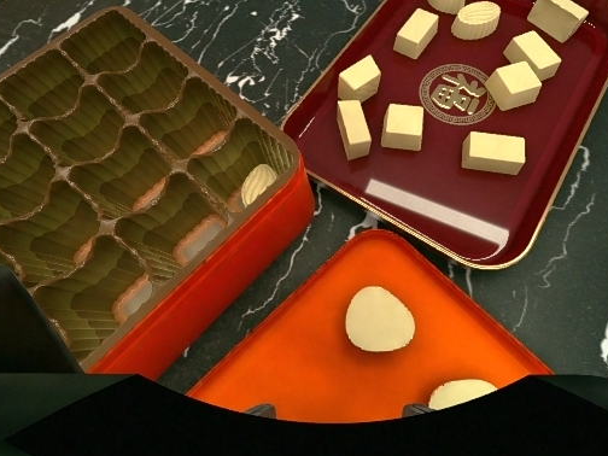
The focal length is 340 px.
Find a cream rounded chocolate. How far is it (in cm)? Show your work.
Pixel: (384, 327)
Opposite edges: (346, 318), (413, 318)
Span in the image = 413 - 346 = 67 px
True span ~ 3.5 cm
Depth = focal length * true span / span in the image = 340 * 3.5 / 67 = 17.8 cm
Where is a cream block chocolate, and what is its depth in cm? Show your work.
Pixel: (565, 24)
Opposite edges: (535, 1), (577, 28)
Span in the image = sqrt((577 - 535)**2 + (28 - 1)**2) = 50 px
True span ~ 3.8 cm
Depth = focal length * true span / span in the image = 340 * 3.8 / 50 = 25.8 cm
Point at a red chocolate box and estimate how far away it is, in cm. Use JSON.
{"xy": [150, 342], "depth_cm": 15.5}
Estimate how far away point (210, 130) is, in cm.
22.7
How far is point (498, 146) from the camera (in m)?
0.213
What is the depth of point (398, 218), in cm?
21.3
